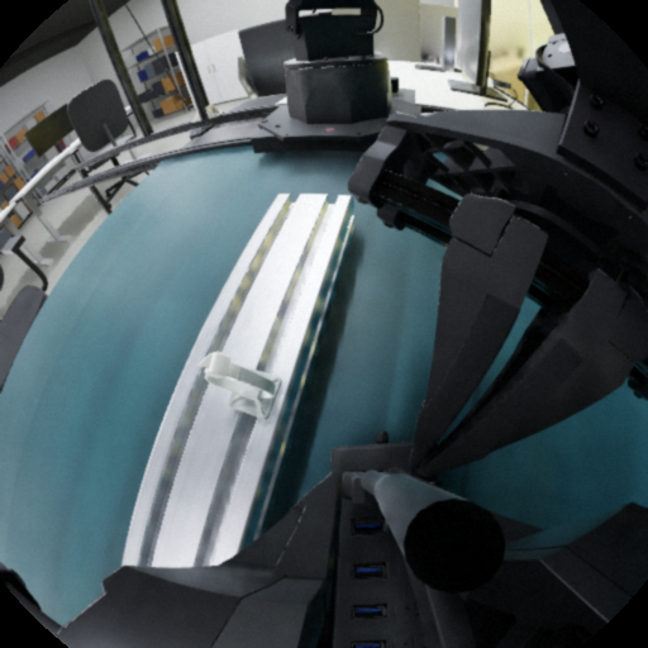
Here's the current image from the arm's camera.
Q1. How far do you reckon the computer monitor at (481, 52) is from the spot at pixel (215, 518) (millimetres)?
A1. 876 millimetres.

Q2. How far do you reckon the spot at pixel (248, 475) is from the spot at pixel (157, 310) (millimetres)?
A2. 154 millimetres.

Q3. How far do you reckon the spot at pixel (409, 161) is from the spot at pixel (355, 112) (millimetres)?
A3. 210 millimetres.

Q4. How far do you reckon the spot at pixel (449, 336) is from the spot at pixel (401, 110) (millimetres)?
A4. 350 millimetres.

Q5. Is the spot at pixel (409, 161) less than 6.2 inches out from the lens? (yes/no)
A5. Yes.

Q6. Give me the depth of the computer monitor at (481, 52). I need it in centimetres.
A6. 36.9 centimetres.

